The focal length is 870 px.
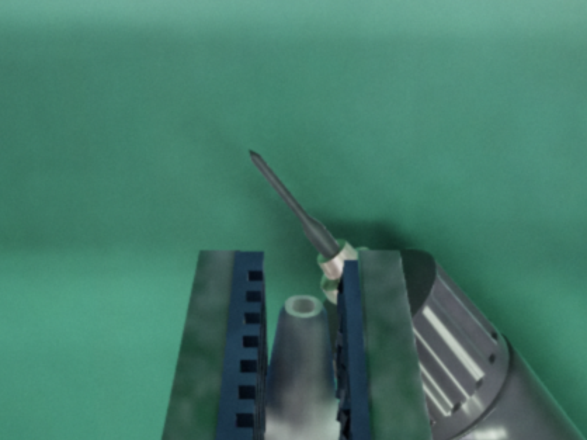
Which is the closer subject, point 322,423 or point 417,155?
point 322,423

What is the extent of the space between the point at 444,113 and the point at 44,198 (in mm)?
86

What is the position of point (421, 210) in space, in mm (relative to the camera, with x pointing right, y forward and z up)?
(28, 187, 2)

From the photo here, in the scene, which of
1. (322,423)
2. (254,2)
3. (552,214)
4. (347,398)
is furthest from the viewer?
(552,214)

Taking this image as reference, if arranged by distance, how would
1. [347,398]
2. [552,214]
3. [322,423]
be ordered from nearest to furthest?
[347,398]
[322,423]
[552,214]

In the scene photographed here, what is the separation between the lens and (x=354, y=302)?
11.5cm

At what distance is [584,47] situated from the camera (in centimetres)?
16.8

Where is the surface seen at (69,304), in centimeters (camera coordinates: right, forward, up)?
(-5.1, 20.1, -1.9)

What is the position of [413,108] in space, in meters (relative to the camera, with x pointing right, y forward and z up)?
(0.024, 0.175, 0.022)

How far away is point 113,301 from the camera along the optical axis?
0.200 metres

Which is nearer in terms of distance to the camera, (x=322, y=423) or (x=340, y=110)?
(x=322, y=423)

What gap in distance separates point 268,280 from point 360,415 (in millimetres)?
97

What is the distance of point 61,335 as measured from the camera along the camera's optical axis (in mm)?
205

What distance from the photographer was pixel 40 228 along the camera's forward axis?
19.1 centimetres

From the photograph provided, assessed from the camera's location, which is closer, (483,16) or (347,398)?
(347,398)

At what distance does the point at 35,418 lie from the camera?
0.717ft

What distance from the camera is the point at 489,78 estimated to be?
0.171 meters

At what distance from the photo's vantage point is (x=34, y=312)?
20.2cm

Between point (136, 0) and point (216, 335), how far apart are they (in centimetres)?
8.0

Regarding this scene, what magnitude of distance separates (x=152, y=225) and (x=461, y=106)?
0.070 m

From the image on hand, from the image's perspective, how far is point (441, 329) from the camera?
16.9cm

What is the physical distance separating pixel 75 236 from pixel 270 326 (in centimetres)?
4.9
